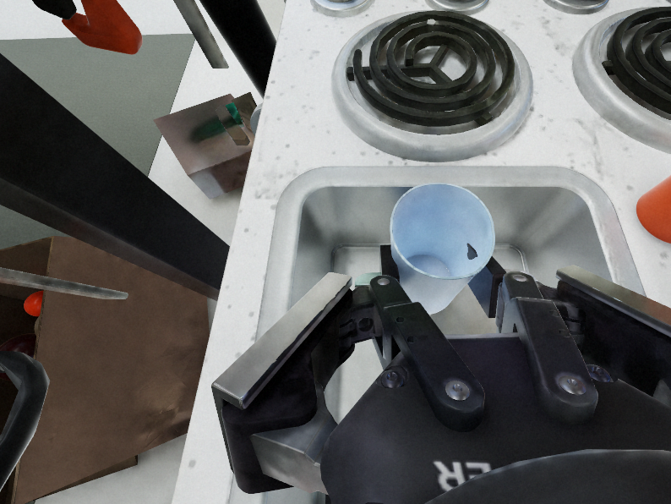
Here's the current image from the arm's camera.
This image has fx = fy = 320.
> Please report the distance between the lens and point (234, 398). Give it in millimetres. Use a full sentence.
The range from the camera to point (234, 398) is 75 mm.
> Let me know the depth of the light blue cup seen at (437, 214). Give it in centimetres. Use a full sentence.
The light blue cup seen at (437, 214) is at a depth of 15.9 cm.
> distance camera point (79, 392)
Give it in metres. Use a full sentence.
Point (79, 392) is at a depth of 0.556 m.
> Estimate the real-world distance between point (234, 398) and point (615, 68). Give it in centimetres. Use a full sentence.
The real-world distance between point (234, 398) and point (615, 68) is approximately 26.5 cm.
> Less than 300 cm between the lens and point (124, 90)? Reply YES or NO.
YES
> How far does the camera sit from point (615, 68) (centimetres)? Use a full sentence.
The estimated depth of point (615, 68) from the camera is 16.9 cm.
